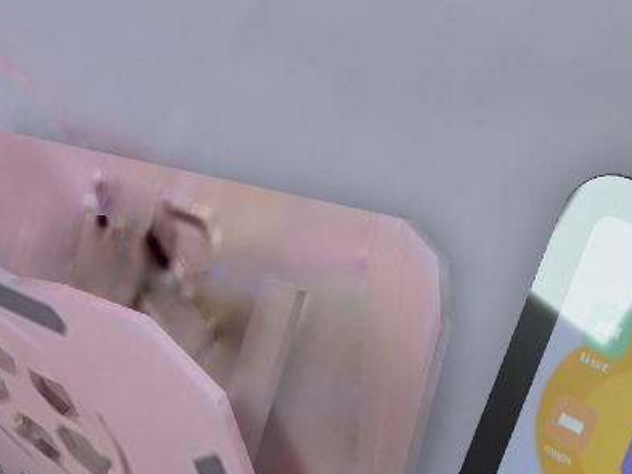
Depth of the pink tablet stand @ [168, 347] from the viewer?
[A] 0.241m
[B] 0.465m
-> A
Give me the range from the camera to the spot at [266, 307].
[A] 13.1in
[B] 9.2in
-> A
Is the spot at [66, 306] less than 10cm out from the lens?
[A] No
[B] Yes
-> A
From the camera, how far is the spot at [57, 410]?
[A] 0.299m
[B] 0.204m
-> A
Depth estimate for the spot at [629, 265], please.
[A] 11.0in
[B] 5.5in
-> A
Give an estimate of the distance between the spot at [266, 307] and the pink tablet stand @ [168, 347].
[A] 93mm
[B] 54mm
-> A
